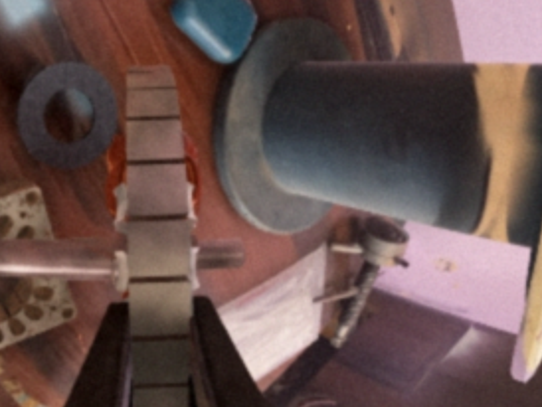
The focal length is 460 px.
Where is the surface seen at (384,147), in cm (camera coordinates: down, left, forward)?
(-2.5, -5.7, 22.3)

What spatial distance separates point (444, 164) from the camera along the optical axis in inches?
7.99

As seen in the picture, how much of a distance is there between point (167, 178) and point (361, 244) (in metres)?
0.316

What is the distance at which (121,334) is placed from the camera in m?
0.083

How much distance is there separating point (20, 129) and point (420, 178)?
7.40 inches

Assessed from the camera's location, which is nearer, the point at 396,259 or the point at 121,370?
the point at 121,370

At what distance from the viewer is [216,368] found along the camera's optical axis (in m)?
0.077

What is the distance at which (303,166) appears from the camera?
0.874ft

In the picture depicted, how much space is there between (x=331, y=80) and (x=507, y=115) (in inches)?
4.22

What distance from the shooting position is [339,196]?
26.5 centimetres

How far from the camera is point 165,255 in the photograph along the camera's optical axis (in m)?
0.089

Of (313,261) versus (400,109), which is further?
(313,261)

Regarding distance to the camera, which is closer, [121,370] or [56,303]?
[121,370]

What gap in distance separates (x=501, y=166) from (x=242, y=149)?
0.149 meters

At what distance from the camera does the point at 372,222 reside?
0.405 meters

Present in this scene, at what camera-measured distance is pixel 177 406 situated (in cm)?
9.6

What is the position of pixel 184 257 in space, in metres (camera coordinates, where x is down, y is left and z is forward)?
(0.011, 0.017, 0.090)
